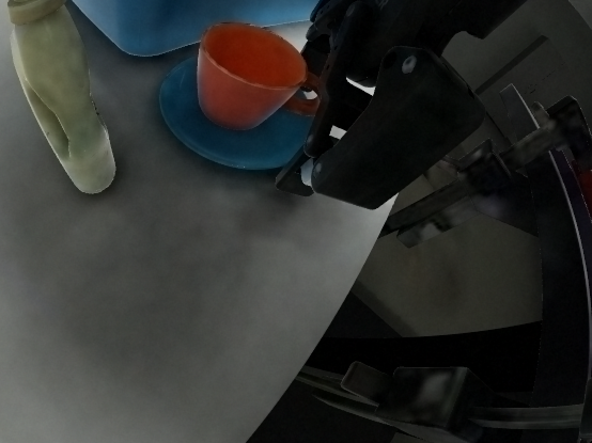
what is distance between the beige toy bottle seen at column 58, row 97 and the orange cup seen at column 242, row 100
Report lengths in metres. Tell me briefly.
0.080 meters or so.
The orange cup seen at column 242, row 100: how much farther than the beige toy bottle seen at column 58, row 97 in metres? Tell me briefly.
Something like 0.064 meters.
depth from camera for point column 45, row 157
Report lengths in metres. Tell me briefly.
0.091 meters, roughly.
